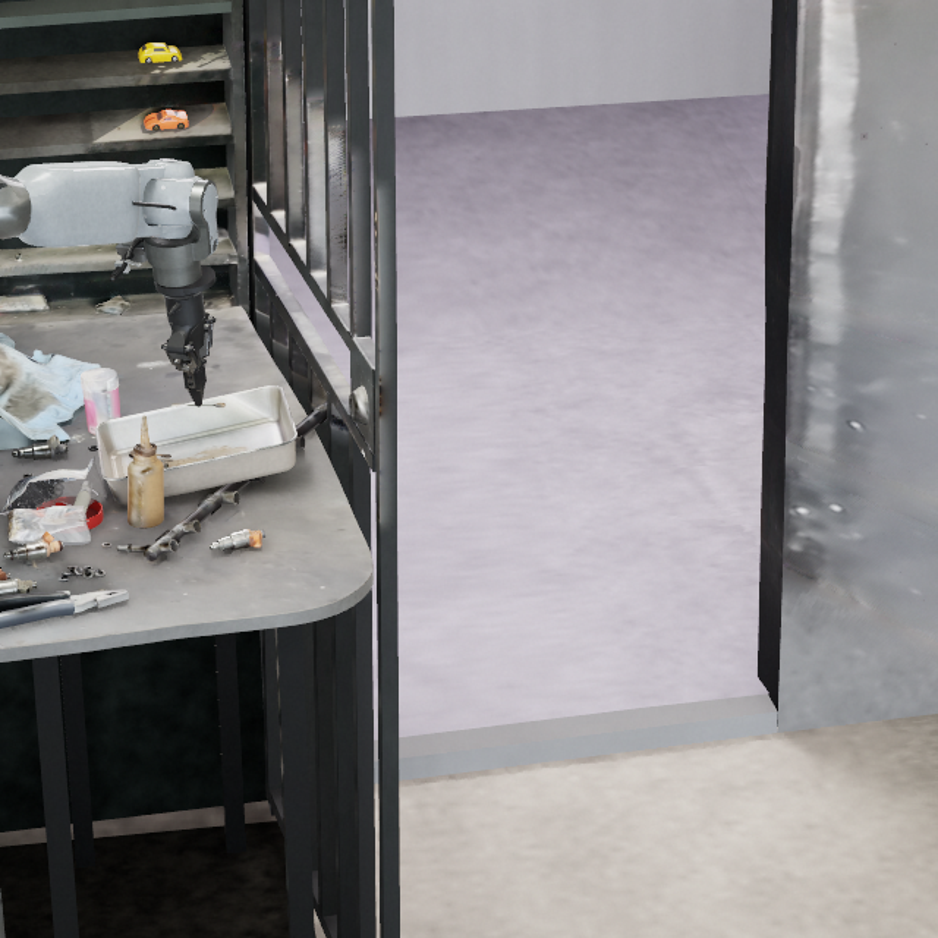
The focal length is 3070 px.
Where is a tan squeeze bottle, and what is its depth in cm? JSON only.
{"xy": [150, 475], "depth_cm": 400.0}
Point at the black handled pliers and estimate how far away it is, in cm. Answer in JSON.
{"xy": [40, 603], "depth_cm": 380.6}
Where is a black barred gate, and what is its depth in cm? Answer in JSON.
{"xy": [285, 208], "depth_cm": 450.8}
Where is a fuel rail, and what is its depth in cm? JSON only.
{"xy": [230, 490], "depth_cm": 410.4}
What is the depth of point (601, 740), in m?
5.399
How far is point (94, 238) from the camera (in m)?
3.747
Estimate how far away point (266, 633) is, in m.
5.063
